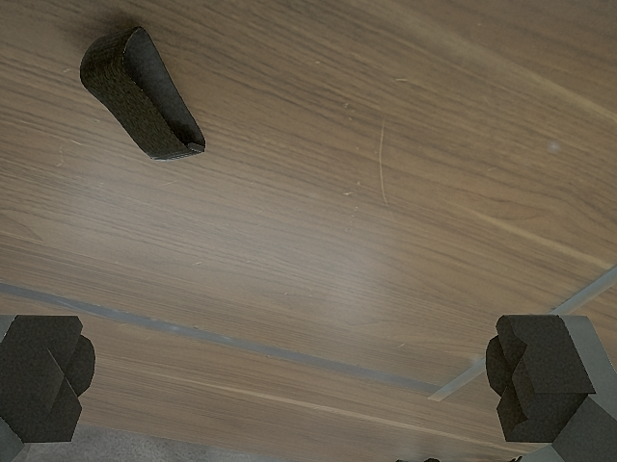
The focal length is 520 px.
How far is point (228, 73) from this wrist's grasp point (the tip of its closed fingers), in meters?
0.237

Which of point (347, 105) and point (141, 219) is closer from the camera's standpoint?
point (347, 105)

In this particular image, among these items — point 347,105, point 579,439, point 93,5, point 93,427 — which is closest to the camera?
point 579,439

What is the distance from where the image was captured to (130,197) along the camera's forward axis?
0.377 m

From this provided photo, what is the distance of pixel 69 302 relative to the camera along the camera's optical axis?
472mm

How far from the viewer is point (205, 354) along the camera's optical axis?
53.7cm

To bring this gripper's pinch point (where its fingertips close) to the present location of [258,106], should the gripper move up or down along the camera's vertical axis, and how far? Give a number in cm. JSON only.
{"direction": "up", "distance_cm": 9.7}

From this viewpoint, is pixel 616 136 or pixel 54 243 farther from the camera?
pixel 54 243

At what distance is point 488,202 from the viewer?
0.379 m

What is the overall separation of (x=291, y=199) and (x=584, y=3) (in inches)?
8.42

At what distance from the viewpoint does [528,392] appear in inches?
3.29

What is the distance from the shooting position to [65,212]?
15.29 inches

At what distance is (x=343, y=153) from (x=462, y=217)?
0.361ft

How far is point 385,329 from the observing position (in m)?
0.501

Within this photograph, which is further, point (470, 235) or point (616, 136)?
point (470, 235)

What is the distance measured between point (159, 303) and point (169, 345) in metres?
0.071

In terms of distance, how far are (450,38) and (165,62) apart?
0.163 m

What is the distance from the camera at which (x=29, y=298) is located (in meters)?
0.468

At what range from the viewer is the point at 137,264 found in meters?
0.432

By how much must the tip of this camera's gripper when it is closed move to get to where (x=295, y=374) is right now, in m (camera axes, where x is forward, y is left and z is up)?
(0.465, 0.011, -0.139)

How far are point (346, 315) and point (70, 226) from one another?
0.818 ft

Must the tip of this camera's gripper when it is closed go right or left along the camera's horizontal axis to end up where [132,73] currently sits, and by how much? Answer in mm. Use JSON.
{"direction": "left", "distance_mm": 99}

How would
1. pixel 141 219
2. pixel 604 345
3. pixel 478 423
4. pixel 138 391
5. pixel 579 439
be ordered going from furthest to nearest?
pixel 478 423 > pixel 138 391 > pixel 604 345 > pixel 141 219 > pixel 579 439

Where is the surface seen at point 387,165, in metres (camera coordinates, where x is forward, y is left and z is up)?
(0.354, -0.054, 0.045)

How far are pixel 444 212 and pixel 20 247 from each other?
1.108 ft

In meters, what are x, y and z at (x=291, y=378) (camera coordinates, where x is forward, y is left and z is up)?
(0.573, 0.019, -0.164)

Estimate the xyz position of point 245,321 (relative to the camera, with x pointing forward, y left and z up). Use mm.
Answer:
(493, 60, -87)
